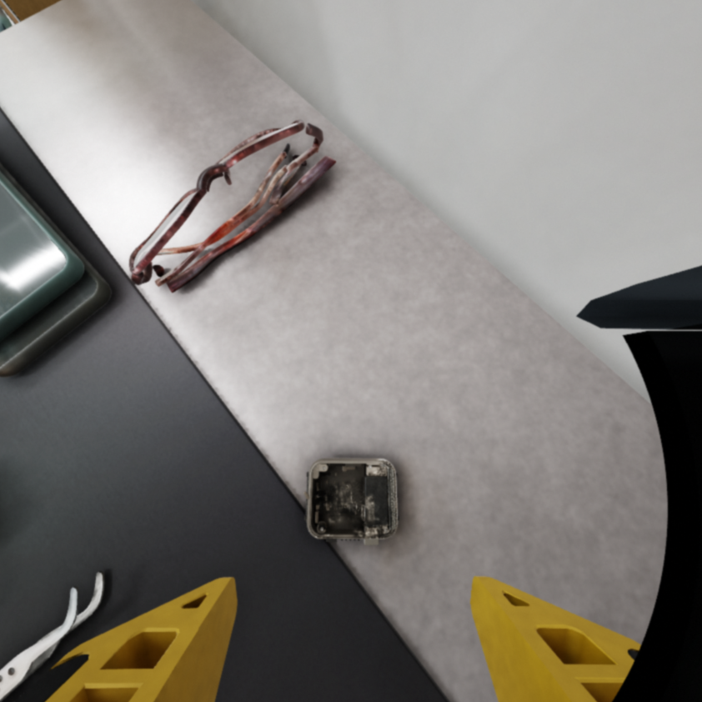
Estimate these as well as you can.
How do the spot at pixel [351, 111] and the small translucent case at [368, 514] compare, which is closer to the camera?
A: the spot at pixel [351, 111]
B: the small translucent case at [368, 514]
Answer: B
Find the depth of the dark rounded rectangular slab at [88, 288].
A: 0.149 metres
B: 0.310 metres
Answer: A
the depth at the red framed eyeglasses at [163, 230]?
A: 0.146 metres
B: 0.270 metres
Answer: A
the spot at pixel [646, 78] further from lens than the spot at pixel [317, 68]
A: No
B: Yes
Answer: A
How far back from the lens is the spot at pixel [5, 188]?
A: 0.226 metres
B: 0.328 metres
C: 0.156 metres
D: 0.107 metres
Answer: C
